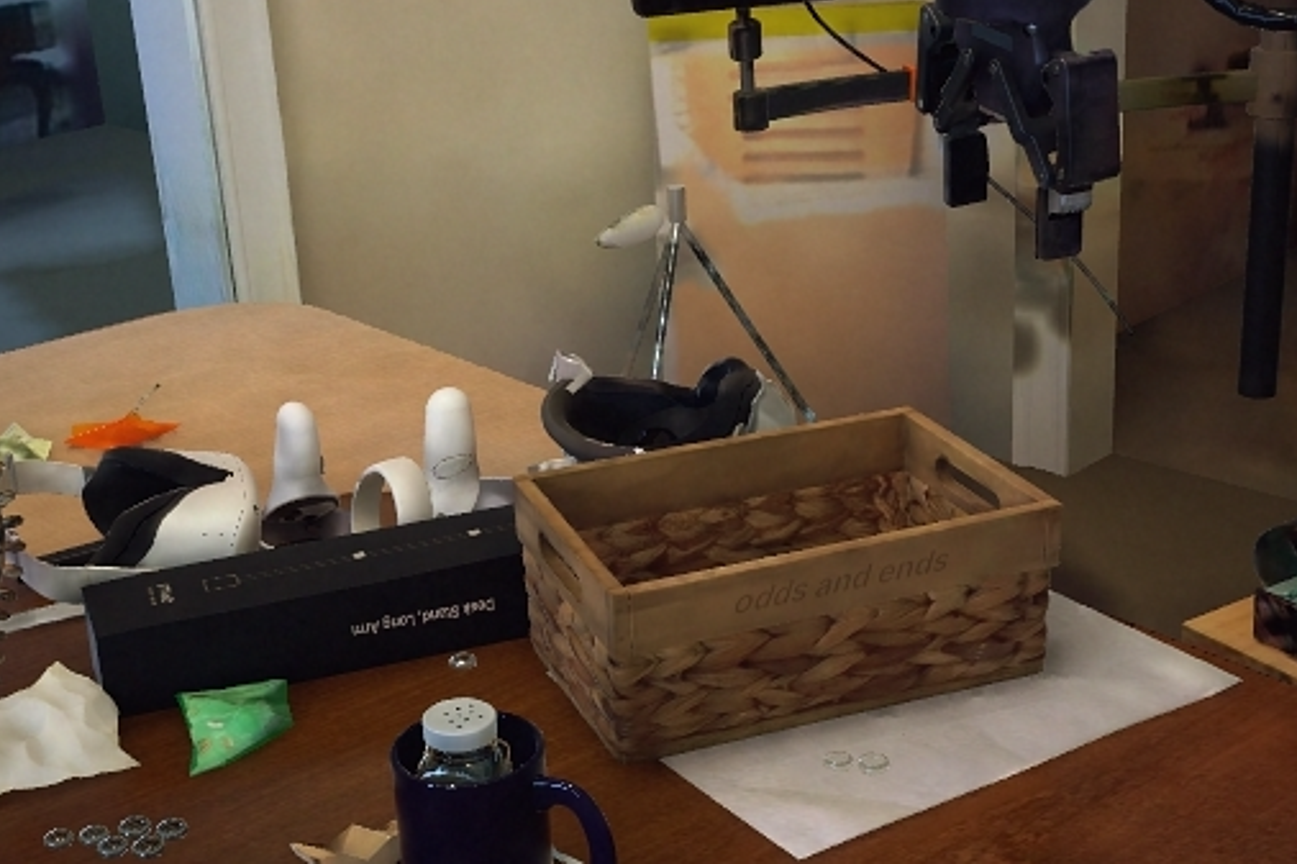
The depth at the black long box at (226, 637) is 127 centimeters.
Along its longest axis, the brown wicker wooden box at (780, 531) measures 35 centimeters.
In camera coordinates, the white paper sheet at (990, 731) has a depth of 117 centimeters.
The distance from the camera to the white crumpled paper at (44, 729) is 121 centimeters.
